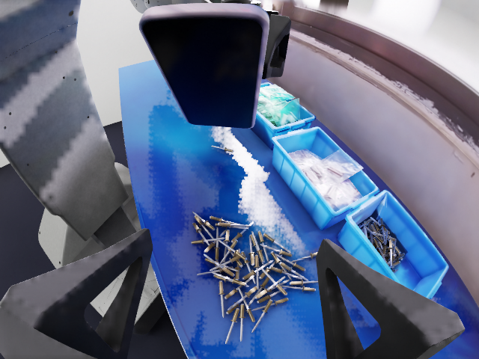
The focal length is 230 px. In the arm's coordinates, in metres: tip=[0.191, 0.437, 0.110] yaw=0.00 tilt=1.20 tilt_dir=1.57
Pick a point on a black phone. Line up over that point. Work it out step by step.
Black phone: pixel (197, 43)
Spot straight below the gripper: (229, 300)
Error right in the image ≈ -0.032 m
Error up in the image ≈ 0.096 m
Image right, in the arm's axes = (cos(yaw), sin(yaw)) = (cos(0.00), sin(0.00)) = (1.000, 0.000)
Image up, in the arm's axes = (-sin(yaw), cos(yaw)) = (0.000, 1.000)
Move = error right · image right + error up · image up = -0.032 · (1.000, 0.000) + 0.096 · (0.000, 1.000) = (-0.032, 0.096) m
Target = tip + move = (0.191, 0.437) + (-0.032, 0.096) = (0.159, 0.533) m
Length of the move = √((-0.032)² + 0.096²) = 0.101 m
Lined up to begin with (within 0.02 m)? 0.101 ≥ 0.02, so no
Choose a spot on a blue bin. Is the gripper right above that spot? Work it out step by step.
Blue bin: pixel (301, 182)
Spot straight below the gripper: (229, 300)
Error right in the image ≈ 0.084 m
Error up in the image ≈ 0.147 m
Image right, in the arm's axes = (cos(yaw), sin(yaw)) = (cos(0.00), sin(0.00)) = (1.000, 0.000)
Image up, in the arm's axes = (-sin(yaw), cos(yaw)) = (0.000, 1.000)
Move = error right · image right + error up · image up = 0.084 · (1.000, 0.000) + 0.147 · (0.000, 1.000) = (0.084, 0.147) m
Target = tip + move = (0.191, 0.437) + (0.084, 0.147) = (0.275, 0.584) m
Length of the move = √(0.084² + 0.147²) = 0.169 m
Lined up (within 0.02 m)? 0.169 ≥ 0.02, so no
